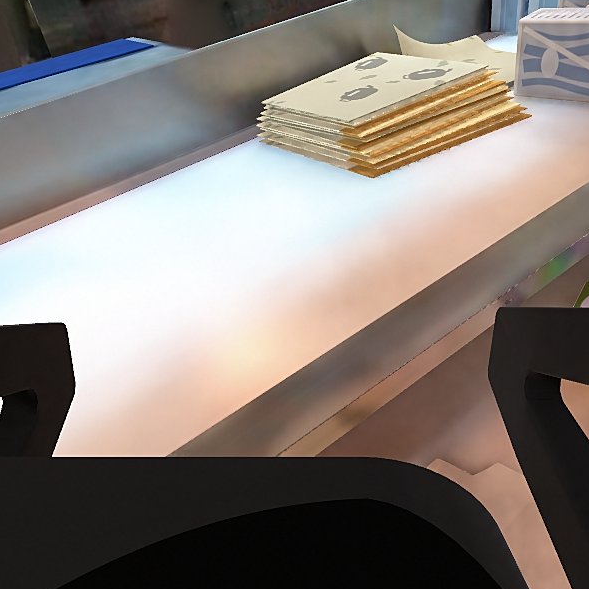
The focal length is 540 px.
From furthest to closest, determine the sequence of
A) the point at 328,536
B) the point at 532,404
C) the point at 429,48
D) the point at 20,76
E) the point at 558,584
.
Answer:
1. the point at 20,76
2. the point at 429,48
3. the point at 558,584
4. the point at 532,404
5. the point at 328,536

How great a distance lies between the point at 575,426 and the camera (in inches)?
3.23

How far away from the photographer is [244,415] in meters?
0.234

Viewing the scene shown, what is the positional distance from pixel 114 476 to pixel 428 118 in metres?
0.444

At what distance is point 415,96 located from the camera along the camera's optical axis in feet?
1.398

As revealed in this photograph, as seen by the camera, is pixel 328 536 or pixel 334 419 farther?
pixel 334 419

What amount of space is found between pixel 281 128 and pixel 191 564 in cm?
47.3

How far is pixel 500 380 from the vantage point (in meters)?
0.096

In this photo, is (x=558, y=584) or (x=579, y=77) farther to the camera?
(x=579, y=77)

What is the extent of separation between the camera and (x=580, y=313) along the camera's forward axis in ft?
0.231

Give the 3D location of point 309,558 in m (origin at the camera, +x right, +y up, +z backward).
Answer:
(0.001, -0.010, -0.020)

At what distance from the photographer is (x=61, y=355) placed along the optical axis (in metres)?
0.095

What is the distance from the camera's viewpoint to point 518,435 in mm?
88

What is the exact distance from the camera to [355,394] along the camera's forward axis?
23.4 centimetres

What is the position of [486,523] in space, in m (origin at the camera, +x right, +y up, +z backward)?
(0.006, -0.008, -0.018)

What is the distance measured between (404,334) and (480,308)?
41 mm

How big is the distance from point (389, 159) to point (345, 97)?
0.079m

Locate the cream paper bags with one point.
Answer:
[354,90]
